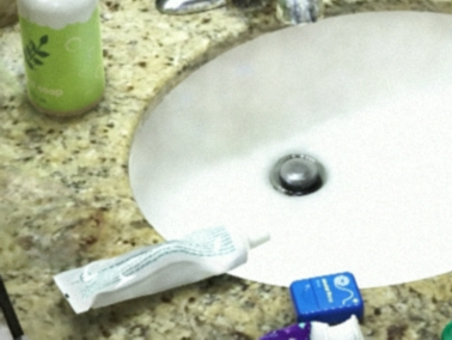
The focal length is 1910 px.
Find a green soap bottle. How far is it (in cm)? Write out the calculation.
Position in the image: (62, 58)
Opposite edges: (21, 43), (101, 36)
Size in pixels = √((101 − 21)² + (43 − 36)²) = 80 px
Real size ≈ 6.6 cm
Depth = focal length × real size / size in pixels = 1910 × 6.6 / 80 = 157.6 cm
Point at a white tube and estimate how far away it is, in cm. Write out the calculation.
Position in the image: (173, 271)
Opposite edges: (64, 296), (248, 239)
Size in pixels = √((248 − 64)² + (296 − 239)²) = 193 px
Real size ≈ 14.6 cm
Depth = focal length × real size / size in pixels = 1910 × 14.6 / 193 = 144.5 cm
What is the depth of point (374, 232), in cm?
172.6
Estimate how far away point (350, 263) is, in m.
1.688
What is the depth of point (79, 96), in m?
1.613
